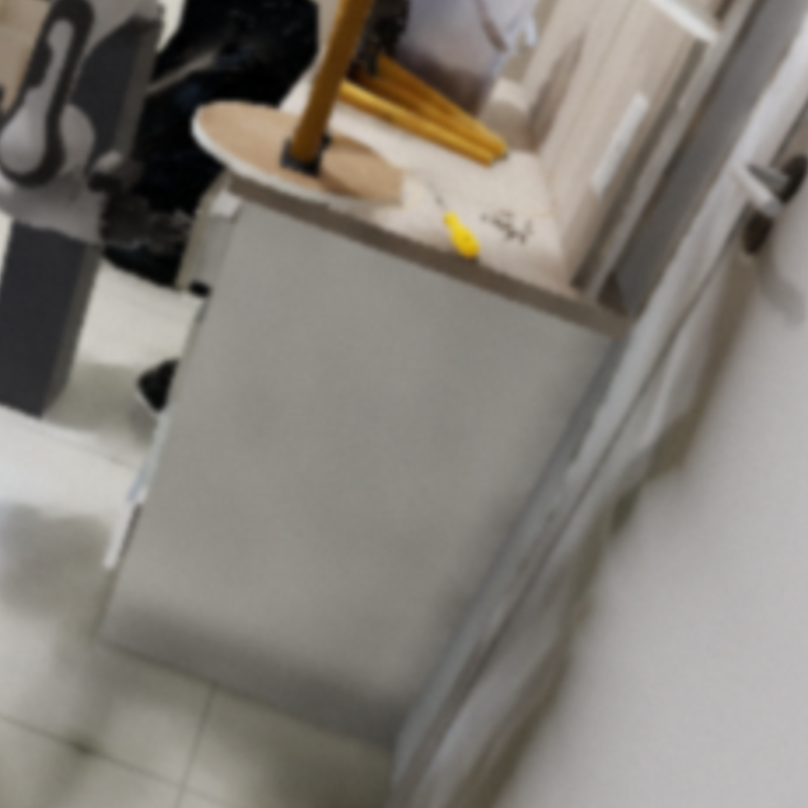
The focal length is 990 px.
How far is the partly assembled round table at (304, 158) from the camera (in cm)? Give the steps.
True span ~ 27.5 cm
Edge pixels: (195, 119), (401, 194)
Span in pixels = sqrt((401 - 195)**2 + (194 - 119)**2) = 219 px
Depth = focal length * true span / span in pixels = 990 * 27.5 / 219 = 124.3 cm
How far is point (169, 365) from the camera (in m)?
2.034
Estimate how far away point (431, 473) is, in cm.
128.4
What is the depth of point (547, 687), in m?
0.983
